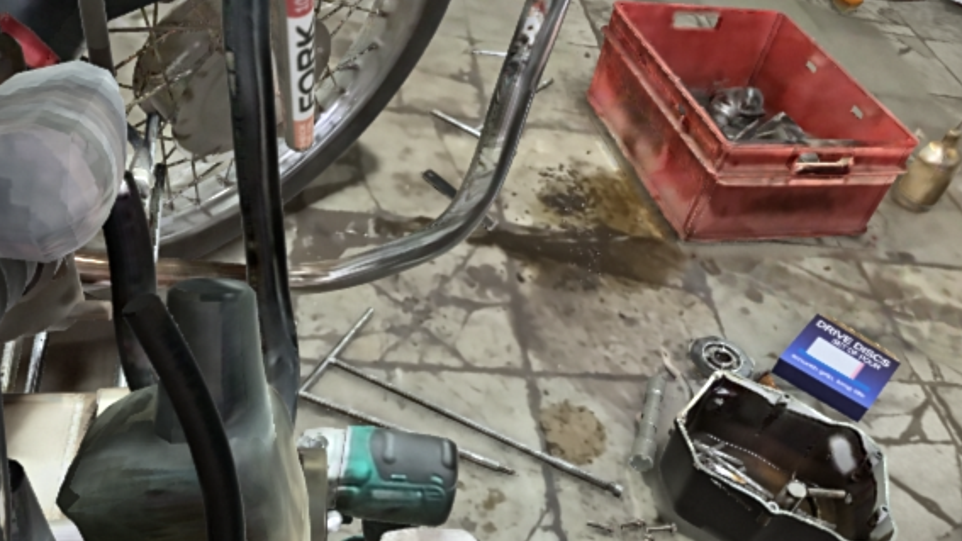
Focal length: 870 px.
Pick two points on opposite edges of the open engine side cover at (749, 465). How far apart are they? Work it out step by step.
True size ≈ 24.7 cm
Edges: (670, 428), (897, 536)
Apparent size = √((897 - 670)² + (536 - 428)²) = 251 px
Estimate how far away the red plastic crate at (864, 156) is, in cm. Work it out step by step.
True size ≈ 50.4 cm
Edges: (599, 117), (917, 137)
Apparent size = √((917 - 599)² + (137 - 117)²) = 319 px
Depth = focal length · true size / apparent size = 870 · 50.4 / 319 = 137.5 cm
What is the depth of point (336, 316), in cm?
106.2
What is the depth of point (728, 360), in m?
1.136
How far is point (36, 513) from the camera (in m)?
0.219
